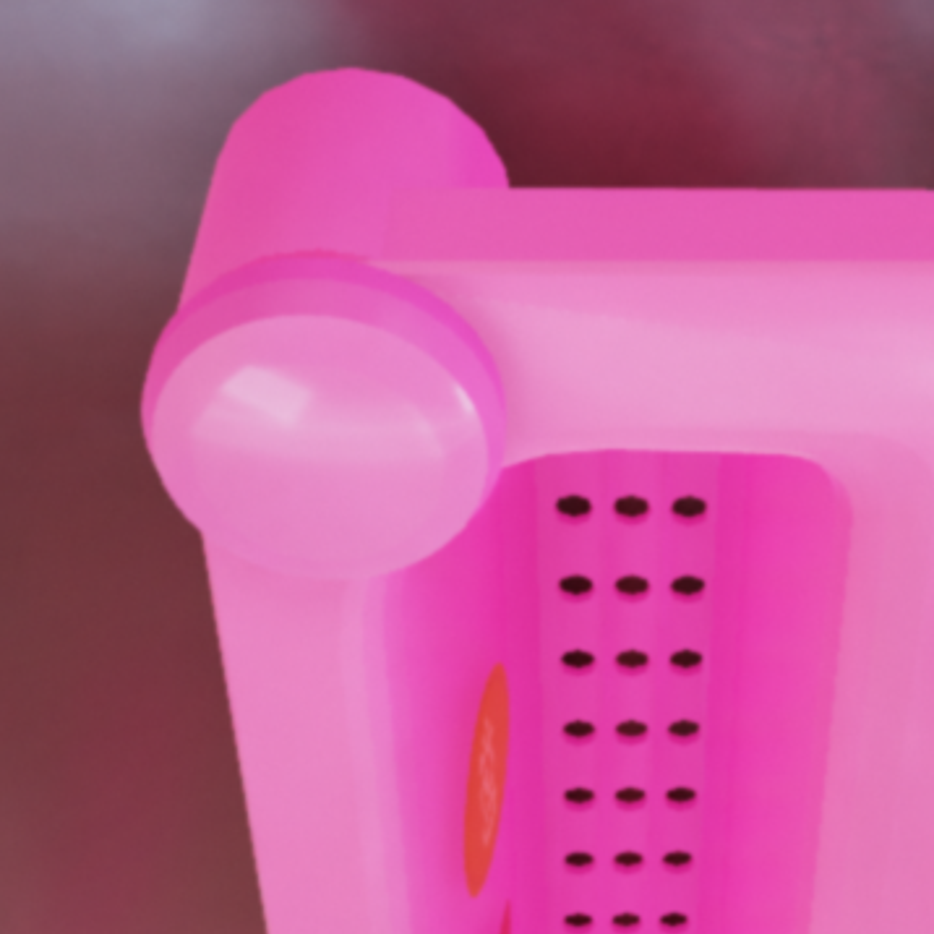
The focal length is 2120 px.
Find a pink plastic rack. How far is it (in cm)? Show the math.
Pixel: (324, 476)
Endpoints: (144, 418), (505, 418)
Size in pixels = 505 − 144 = 361 px
True size ≈ 2.9 cm
Depth = focal length × true size / size in pixels = 2120 × 2.9 / 361 = 17.0 cm
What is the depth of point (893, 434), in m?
0.178
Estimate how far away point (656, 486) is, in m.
0.257
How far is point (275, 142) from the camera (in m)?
0.183
